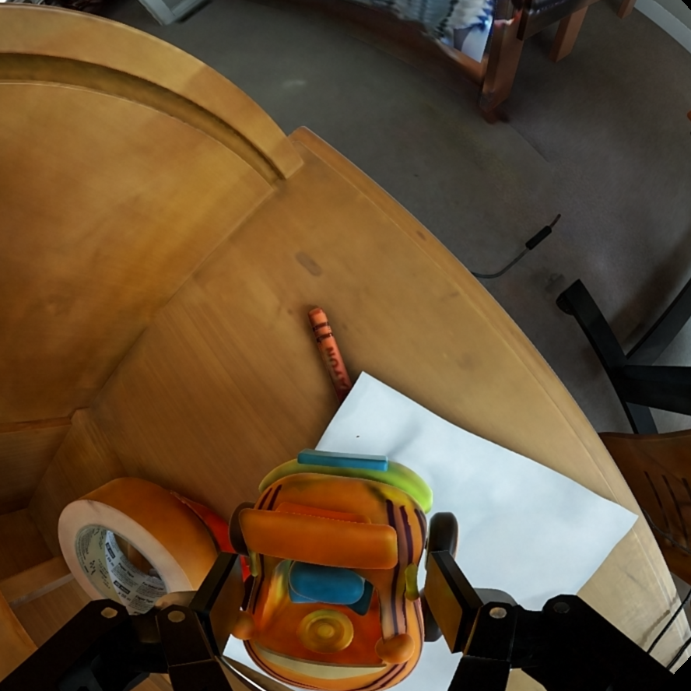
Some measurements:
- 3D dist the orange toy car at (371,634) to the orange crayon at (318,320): 15.7 centimetres
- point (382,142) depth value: 93.1 centimetres
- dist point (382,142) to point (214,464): 105.3 centimetres
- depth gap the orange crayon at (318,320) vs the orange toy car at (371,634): 8.8 centimetres
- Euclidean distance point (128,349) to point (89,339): 4.5 centimetres
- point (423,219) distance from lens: 90.0 centimetres
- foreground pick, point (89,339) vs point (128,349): point (89,339)
